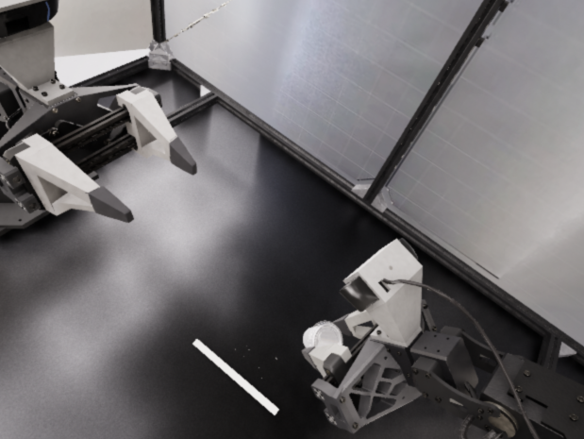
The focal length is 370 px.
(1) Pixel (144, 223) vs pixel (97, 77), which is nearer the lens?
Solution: Pixel (144, 223)
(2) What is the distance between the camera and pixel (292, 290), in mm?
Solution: 617 millimetres
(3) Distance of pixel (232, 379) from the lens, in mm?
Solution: 519 millimetres
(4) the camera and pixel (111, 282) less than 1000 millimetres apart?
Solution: Yep
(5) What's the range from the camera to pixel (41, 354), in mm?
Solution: 485 millimetres
